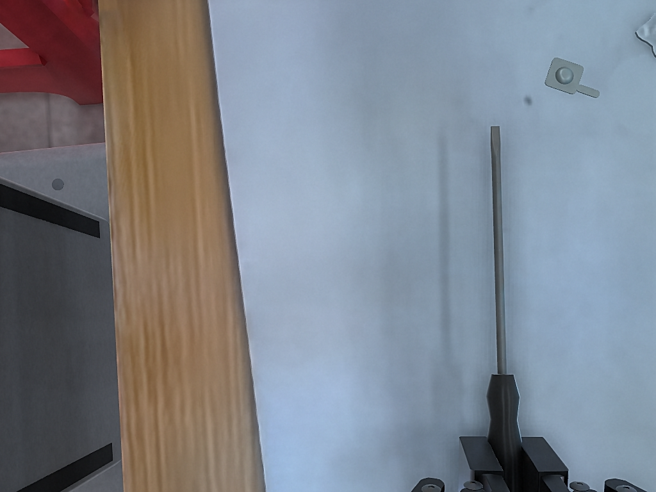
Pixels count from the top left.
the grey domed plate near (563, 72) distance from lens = 8.4 inches.
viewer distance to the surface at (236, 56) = 8.7 inches.
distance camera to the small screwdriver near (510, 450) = 7.1 inches.
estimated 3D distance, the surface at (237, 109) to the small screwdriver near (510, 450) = 5.0 inches.
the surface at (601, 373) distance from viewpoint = 8.1 inches.
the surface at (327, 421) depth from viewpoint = 8.2 inches.
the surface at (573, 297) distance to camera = 8.2 inches.
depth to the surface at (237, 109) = 8.6 inches.
